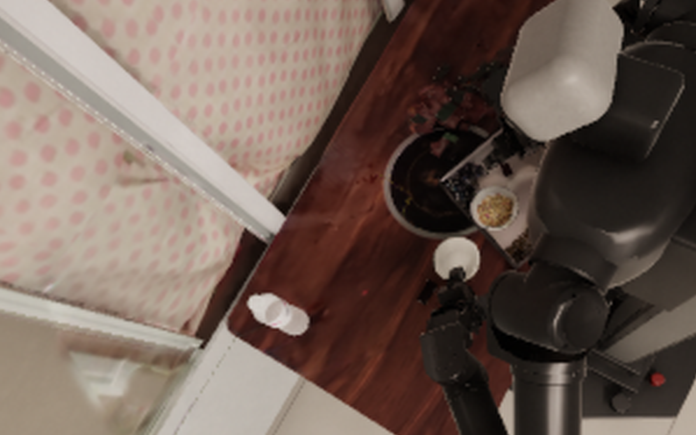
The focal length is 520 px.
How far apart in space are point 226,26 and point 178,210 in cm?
39.0

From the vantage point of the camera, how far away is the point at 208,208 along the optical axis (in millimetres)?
1247

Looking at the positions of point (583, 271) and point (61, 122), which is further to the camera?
point (61, 122)

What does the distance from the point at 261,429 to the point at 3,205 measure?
1355 mm

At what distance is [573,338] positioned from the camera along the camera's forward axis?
0.562 metres

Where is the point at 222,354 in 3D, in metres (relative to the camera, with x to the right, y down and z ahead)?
(-0.349, 0.399, 1.468)

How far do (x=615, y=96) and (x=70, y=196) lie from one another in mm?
841

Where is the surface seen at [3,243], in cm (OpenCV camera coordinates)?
(-54.4, 5.0, 87.7)

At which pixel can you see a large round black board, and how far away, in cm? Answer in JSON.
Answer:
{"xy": [431, 217], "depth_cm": 129.4}

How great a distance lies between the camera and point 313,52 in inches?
55.50

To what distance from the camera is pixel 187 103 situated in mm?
1081

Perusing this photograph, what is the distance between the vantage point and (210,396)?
150.5 centimetres

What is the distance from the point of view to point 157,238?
1118 millimetres

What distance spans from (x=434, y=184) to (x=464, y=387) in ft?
2.019

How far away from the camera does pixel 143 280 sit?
45.25 inches

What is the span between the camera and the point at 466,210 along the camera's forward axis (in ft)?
4.164
